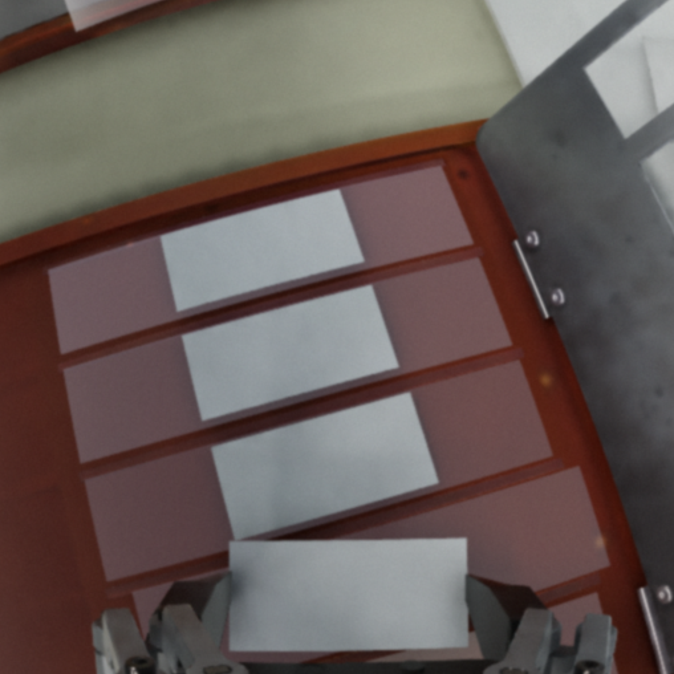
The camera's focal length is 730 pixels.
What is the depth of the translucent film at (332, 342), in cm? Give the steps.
Actual span ≈ 17.1 cm
Edge pixels: (71, 414), (494, 298)
Span in pixels = √((494 - 71)² + (414 - 298)²) = 439 px
Distance = focal length · actual span / span in pixels = 730 · 17.1 / 439 = 28.4 cm
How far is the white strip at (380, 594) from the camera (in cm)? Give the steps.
Actual span ≈ 7.5 cm
Edge pixels: (230, 597), (465, 593)
Span in pixels = √((465 - 230)² + (597 - 593)²) = 235 px
Distance = focal length · actual span / span in pixels = 730 · 7.5 / 235 = 23.3 cm
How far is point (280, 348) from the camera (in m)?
0.272
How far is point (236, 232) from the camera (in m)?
0.283
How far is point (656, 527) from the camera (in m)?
0.238
